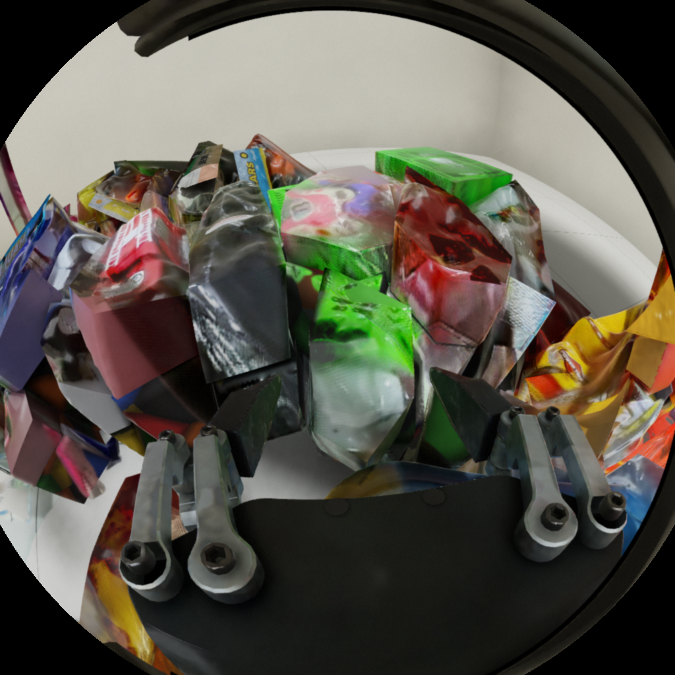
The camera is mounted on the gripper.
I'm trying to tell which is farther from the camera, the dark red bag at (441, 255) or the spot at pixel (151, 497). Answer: dark red bag at (441, 255)
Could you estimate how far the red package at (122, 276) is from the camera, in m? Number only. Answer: 0.167
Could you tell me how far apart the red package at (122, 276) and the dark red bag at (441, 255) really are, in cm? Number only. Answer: 25.0
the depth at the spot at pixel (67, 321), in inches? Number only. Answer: 6.2
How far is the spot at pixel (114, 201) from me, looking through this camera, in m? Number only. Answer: 0.344
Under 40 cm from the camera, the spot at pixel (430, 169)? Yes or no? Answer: yes
